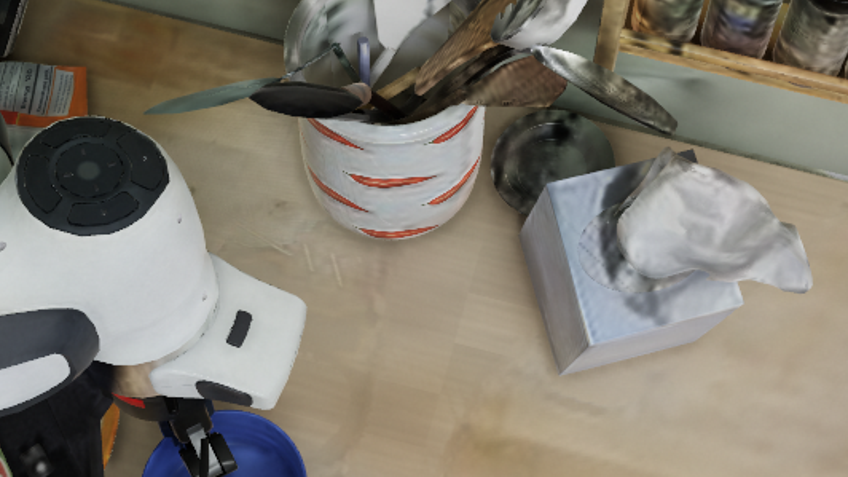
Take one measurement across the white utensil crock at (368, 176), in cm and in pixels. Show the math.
Physical size ≈ 12.5 cm
Endpoints: (309, 181), (478, 167)
Size in pixels = √((478 - 309)² + (181 - 167)²) = 170 px
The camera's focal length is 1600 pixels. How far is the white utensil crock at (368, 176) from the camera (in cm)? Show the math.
Depth = focal length × physical size / size in pixels = 1600 × 12.5 / 170 = 117.6 cm
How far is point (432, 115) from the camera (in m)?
1.08
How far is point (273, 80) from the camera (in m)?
1.04
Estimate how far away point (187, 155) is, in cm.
124.7
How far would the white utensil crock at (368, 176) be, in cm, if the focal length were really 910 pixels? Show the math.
Depth = focal length × physical size / size in pixels = 910 × 12.5 / 170 = 66.9 cm
